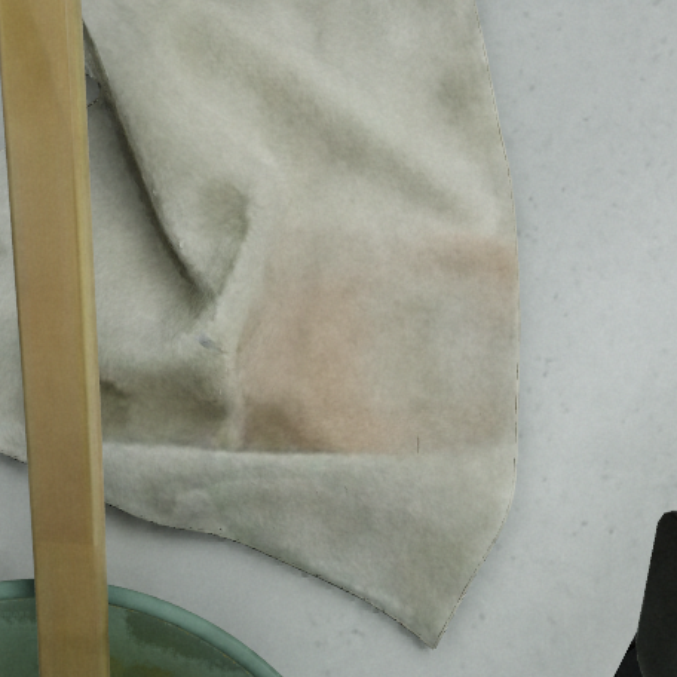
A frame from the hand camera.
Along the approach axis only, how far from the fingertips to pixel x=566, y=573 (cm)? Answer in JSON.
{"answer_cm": 14.3}
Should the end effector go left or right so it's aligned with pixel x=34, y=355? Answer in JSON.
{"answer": "left"}
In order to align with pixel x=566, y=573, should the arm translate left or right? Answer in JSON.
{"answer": "right"}
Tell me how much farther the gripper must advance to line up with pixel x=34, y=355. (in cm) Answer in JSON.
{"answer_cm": 5.5}
